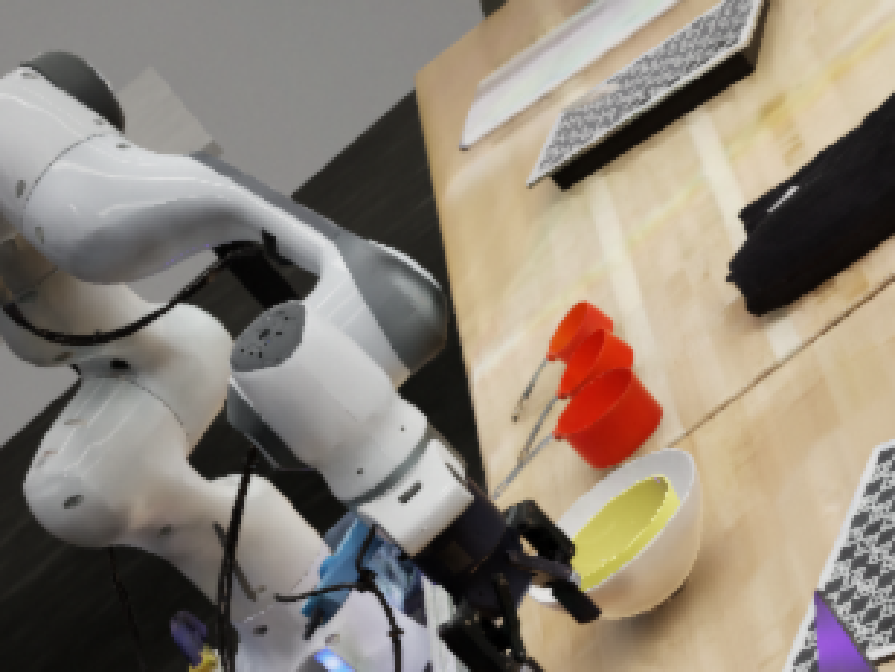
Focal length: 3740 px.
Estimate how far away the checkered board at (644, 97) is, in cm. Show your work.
True size: about 30.6 cm
Edges: (529, 175), (766, 17)
Size in the image = sqrt((766 - 529)^2 + (175 - 17)^2) = 285 px
Distance from the camera = focal length * true size / size in the image = 3740 * 30.6 / 285 = 401.6 cm
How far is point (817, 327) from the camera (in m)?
3.311
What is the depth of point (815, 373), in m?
3.237
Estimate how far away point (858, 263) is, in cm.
336.0
